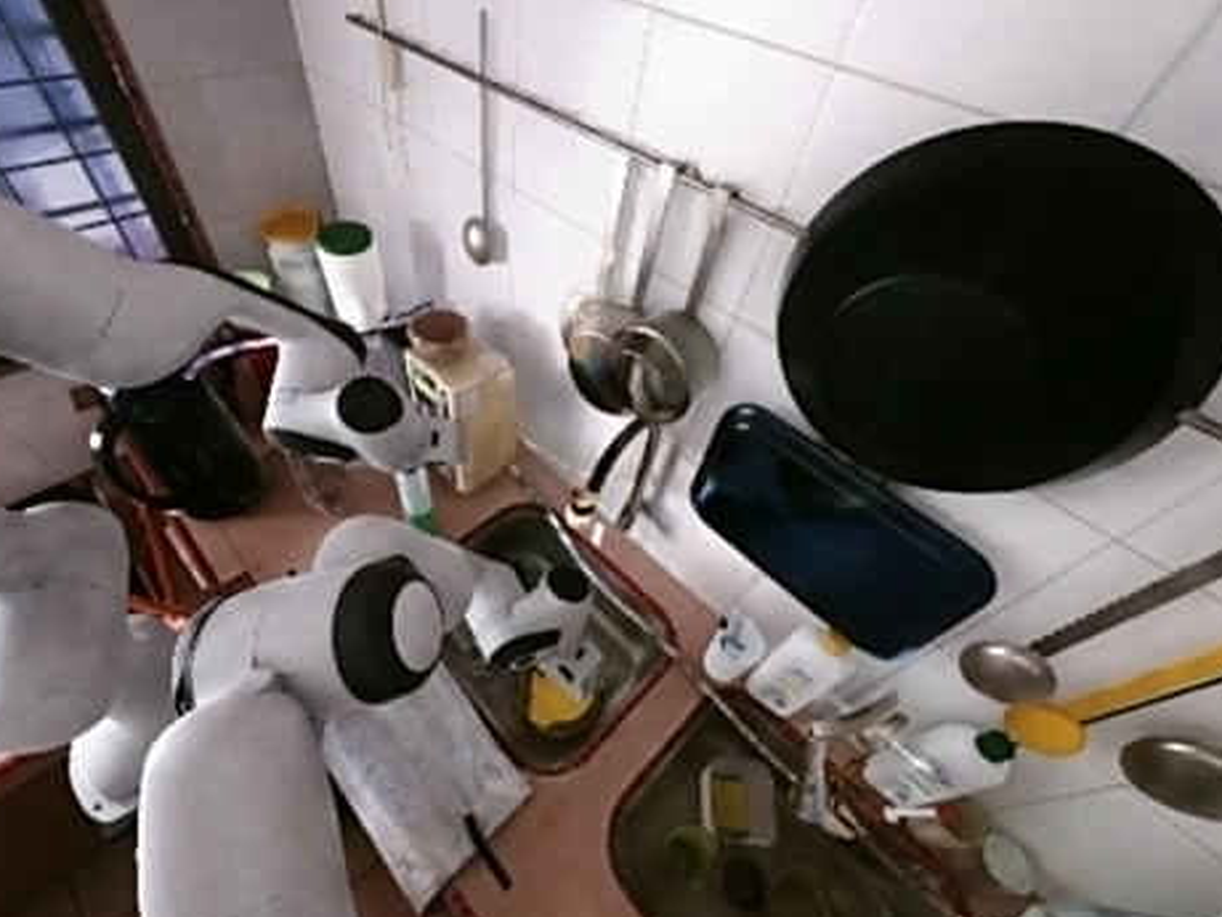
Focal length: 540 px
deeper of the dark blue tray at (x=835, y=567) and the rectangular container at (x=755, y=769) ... the rectangular container
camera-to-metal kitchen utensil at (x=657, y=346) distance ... 64 cm
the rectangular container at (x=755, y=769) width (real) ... 11 cm
